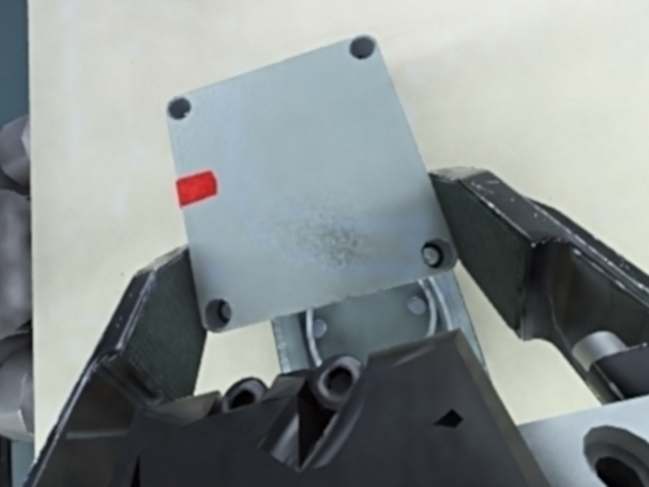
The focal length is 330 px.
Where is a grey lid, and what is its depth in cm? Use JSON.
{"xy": [322, 180], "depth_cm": 9.8}
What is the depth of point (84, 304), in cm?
19.3
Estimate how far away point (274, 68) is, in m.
0.109
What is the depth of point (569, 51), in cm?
17.5
